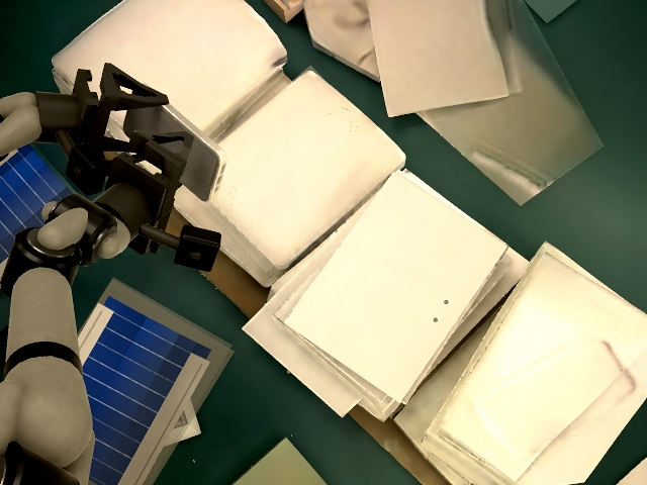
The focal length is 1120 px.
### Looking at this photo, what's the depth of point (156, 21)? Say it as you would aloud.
One hundred forty-nine centimetres.

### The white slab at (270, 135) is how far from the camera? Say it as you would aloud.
One hundred fifty-one centimetres.

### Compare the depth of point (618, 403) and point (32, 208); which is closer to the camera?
Point (618, 403).

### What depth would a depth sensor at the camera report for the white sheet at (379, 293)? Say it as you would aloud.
One hundred thirty-nine centimetres.

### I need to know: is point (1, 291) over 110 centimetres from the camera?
Yes.

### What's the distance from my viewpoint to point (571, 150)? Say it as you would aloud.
One hundred fifty-seven centimetres.

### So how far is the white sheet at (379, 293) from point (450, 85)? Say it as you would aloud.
Thirty-six centimetres.

